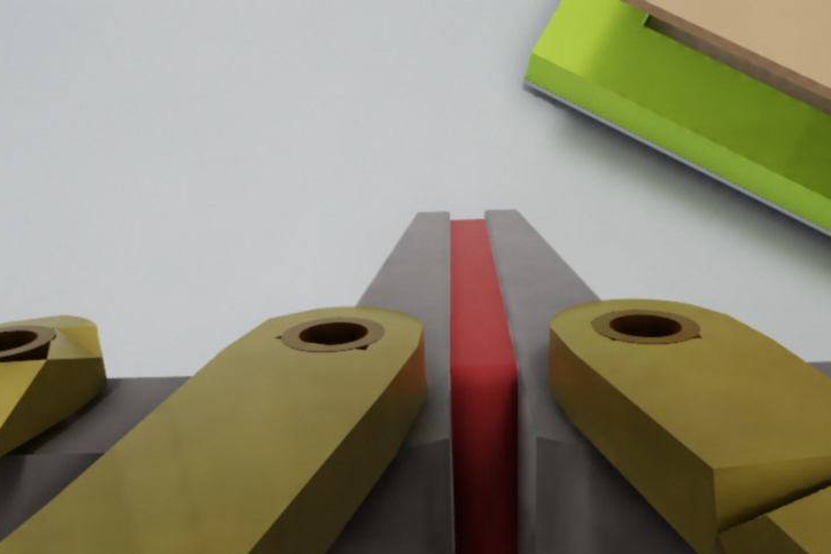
**Question:** how far left-right is the point at [504, 185] relative to the hand
**Answer:** Right: 10 millimeters.

**Question:** from the fingertips, is the point at [30, 71] under 300 millimeters away
Write 1 for yes and 0 for no.
**Answer:** 1

**Question:** Is the point at [473, 109] on the gripper's line, within 40 millimeters? Write 1 for yes and 0 for no.
**Answer:** 1

**Question:** Need the vertical delta between the gripper's pointing axis and the point at [504, 185] in tool coordinates.
**Answer:** Up: 3 millimeters.

**Question:** Quick check: fingertips to the point at [473, 109], along the approach axis, how far?
**Answer:** 92 millimeters.

